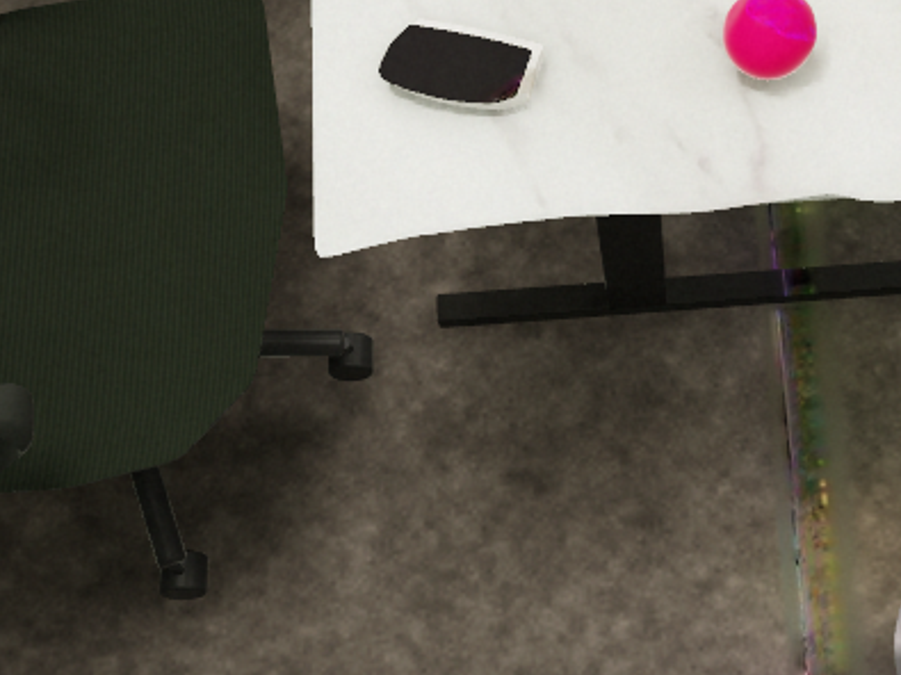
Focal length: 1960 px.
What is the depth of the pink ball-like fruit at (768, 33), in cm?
158.1
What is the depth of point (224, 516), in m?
2.18
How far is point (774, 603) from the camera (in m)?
2.14
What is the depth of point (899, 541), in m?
2.17
